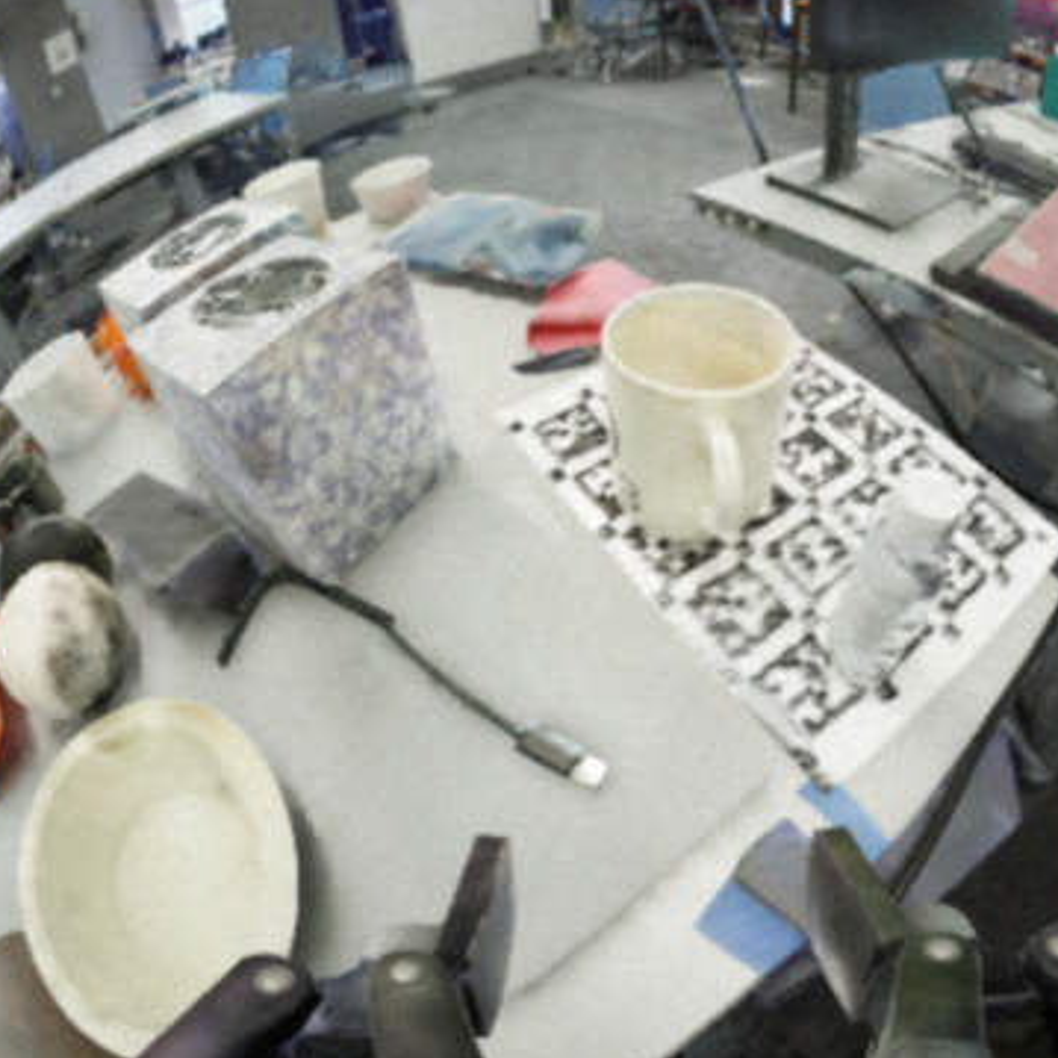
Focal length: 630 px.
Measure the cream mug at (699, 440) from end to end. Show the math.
Real span ≈ 12.4 cm
Endpoints: (699, 282), (699, 539)
Span in the image = 539 - 282 = 257 px
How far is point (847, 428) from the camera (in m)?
0.354
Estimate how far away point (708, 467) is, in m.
0.265
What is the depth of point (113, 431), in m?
0.396
